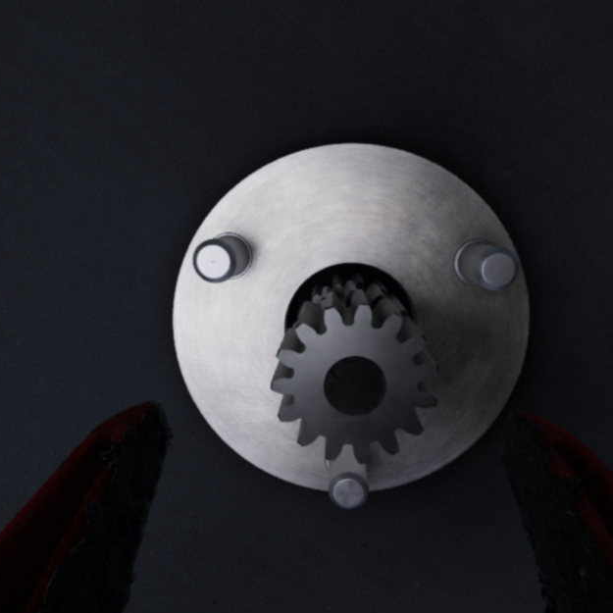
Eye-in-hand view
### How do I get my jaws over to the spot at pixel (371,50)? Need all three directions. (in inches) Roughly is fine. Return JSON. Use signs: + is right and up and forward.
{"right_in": 1, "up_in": 3, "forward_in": 5}

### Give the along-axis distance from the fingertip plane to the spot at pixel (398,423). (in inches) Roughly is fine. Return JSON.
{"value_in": 1}

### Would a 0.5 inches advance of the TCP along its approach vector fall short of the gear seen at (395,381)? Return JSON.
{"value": true}

